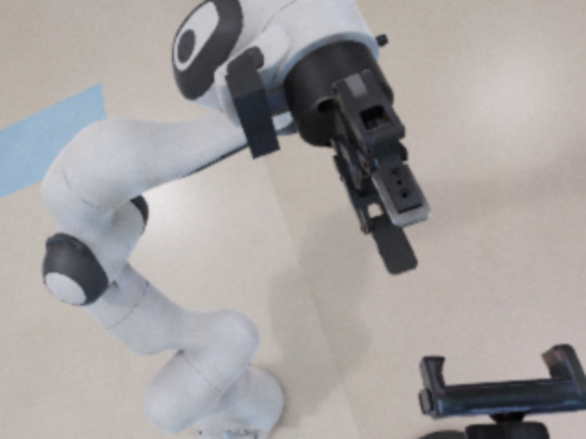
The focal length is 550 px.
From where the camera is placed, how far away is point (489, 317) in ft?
4.173

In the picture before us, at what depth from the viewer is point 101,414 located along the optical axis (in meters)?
1.326

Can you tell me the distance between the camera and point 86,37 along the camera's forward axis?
198.3 centimetres

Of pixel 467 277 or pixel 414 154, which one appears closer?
pixel 467 277

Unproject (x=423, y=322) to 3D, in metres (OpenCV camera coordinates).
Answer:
(0.262, 0.224, 1.290)

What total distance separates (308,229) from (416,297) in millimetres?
299

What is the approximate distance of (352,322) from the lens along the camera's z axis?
4.320 feet

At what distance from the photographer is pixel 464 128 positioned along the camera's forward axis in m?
1.477

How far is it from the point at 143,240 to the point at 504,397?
4.295ft

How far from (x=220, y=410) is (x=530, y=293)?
690 mm

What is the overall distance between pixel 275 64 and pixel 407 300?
3.165 feet

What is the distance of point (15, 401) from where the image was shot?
4.541 ft

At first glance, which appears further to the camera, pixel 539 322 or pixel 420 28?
pixel 420 28

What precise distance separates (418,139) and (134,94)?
91.8cm

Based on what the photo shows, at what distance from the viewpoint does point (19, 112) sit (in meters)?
1.893

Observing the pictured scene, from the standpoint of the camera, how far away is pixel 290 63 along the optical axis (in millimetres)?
438

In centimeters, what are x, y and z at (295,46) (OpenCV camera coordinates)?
(-0.2, -13.3, 43.1)

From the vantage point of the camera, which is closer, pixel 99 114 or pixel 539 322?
pixel 539 322

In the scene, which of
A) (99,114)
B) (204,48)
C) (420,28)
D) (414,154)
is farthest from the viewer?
(99,114)

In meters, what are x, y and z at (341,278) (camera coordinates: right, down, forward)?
(0.098, 0.141, 1.367)

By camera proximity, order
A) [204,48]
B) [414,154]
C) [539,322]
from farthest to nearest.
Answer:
[414,154] > [539,322] > [204,48]

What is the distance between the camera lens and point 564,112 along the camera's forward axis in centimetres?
144.4

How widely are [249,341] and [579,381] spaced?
2.210 feet
